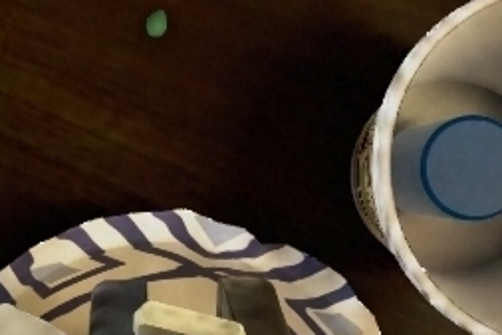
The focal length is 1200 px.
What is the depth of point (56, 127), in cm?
39.1
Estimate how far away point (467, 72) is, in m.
0.364
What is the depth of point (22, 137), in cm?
39.1
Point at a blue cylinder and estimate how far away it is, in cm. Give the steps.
Position in the image: (441, 185)
Edge pixels: (458, 117), (458, 220)
Apparent size = 220 − 117 = 103 px
Actual size ≈ 2.7 cm
Distance = focal length × actual size / apparent size = 1200 × 2.7 / 103 = 31.5 cm
